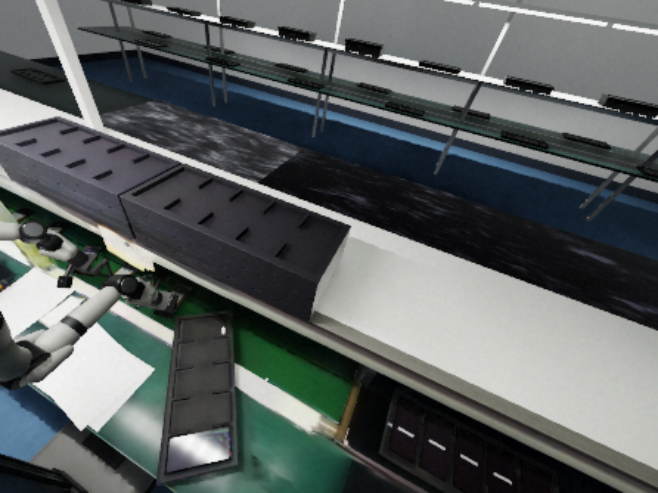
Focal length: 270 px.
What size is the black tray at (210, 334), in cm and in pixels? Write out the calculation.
Physical size ≈ 49.4 cm
Edge pixels: (191, 314), (197, 476)
Size in pixels = √((197 − 191)² + (476 − 314)²) = 162 px
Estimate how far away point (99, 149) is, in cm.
77.0
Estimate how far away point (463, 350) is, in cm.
59.4
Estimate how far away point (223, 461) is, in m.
0.748
